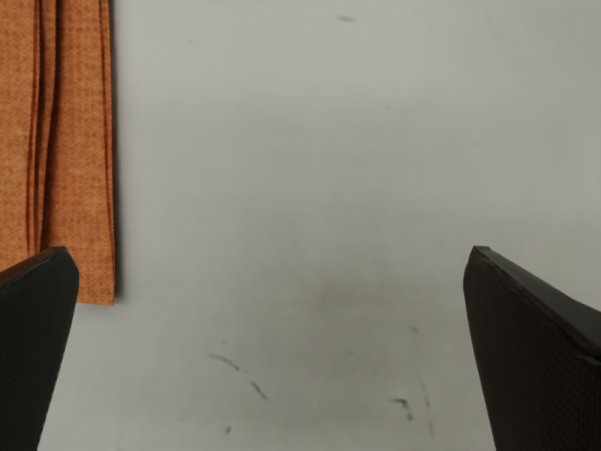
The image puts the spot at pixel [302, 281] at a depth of 30.4 centimeters.
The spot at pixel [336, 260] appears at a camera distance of 30.1 centimeters.
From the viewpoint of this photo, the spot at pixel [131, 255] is 30.0 centimeters away.
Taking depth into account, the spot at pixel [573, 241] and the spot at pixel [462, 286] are 5.2 centimeters apart.
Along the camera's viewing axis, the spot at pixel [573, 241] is 29.8 centimeters out.
